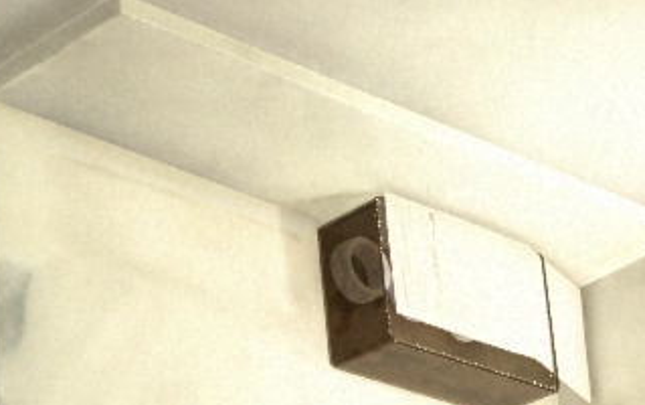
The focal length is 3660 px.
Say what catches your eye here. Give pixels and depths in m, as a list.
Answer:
- white paper (441, 264): 2.929 m

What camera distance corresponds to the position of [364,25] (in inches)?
107.08

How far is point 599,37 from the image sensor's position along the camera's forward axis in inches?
108.91

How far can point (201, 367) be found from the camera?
2.789 meters

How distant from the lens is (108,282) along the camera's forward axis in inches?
108.27

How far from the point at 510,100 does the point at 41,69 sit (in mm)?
380

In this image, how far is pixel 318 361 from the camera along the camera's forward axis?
9.489 ft

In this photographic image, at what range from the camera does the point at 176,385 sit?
276.1 cm

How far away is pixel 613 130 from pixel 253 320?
32.5 centimetres

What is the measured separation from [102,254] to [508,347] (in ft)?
1.237

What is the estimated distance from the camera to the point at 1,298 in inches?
104.73

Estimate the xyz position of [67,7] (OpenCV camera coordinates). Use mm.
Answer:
(-184, -141, 2660)

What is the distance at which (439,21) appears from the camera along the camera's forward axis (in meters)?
2.724

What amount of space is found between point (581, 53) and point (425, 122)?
14.3 cm

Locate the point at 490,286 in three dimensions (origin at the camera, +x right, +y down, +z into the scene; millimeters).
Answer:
(136, 68, 2963)
